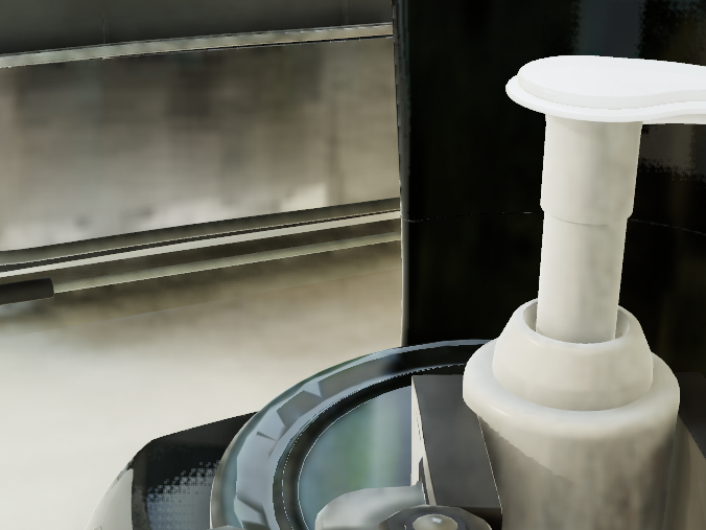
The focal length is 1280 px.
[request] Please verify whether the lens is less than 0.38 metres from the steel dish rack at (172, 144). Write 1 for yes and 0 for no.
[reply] 0
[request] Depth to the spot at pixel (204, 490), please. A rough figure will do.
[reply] 0.35 metres
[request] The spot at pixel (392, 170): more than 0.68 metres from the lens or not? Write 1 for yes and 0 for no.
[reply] 0
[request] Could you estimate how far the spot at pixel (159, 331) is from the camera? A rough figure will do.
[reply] 0.54 metres
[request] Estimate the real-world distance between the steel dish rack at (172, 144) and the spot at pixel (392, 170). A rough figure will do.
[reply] 0.10 metres
